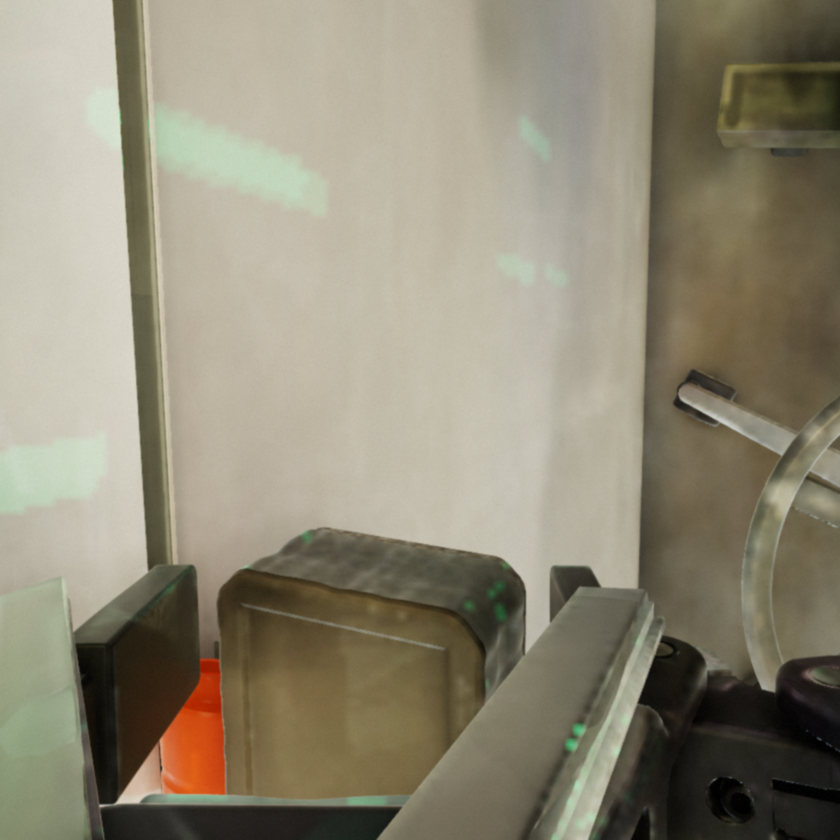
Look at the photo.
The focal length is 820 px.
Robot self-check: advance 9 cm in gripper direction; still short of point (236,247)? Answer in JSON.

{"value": false}

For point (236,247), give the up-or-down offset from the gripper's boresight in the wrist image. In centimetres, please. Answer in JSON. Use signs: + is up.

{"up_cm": 6.9}

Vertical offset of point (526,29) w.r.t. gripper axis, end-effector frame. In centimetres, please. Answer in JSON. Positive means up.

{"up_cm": 19.8}

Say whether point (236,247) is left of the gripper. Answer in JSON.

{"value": true}

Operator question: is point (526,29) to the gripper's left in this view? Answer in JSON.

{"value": false}

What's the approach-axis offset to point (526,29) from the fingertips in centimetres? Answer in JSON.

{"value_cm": 28.3}

